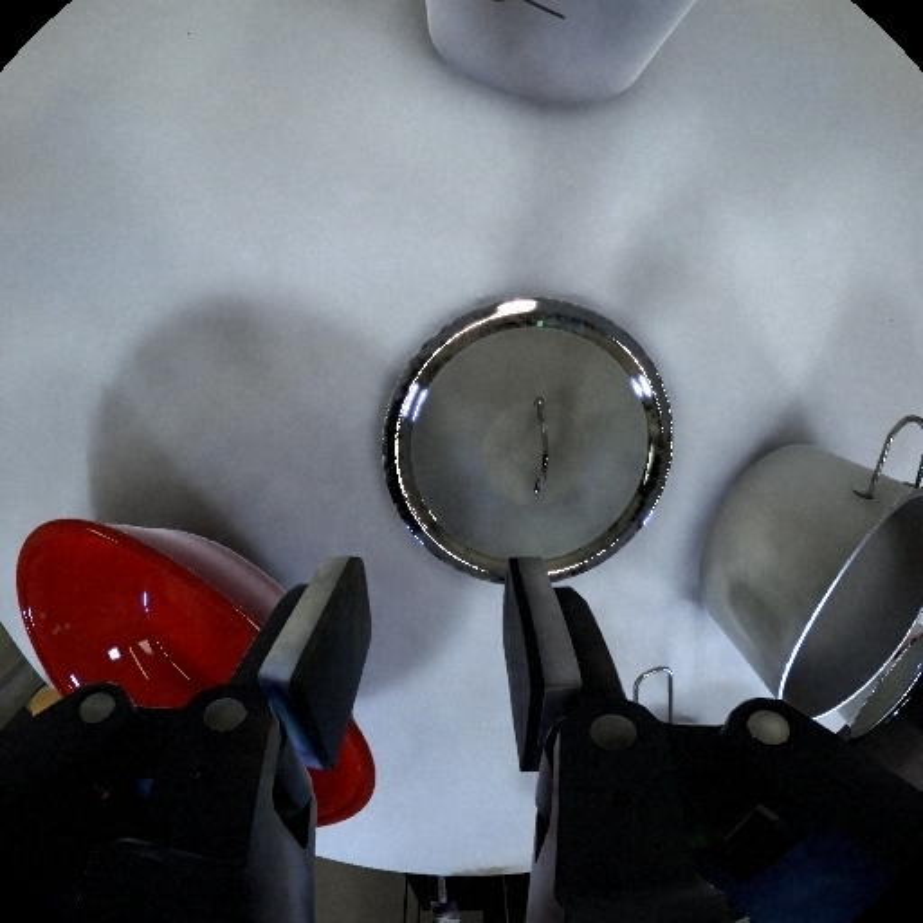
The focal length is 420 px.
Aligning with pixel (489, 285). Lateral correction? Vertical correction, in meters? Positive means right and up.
0.014, 0.067

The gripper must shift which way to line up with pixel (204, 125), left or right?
left

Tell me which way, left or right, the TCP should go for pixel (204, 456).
left

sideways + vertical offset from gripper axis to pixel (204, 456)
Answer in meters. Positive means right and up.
-0.091, 0.012

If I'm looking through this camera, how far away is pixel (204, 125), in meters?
0.099

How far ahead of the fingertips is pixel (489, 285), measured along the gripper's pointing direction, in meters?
0.060

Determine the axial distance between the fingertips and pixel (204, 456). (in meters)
0.059

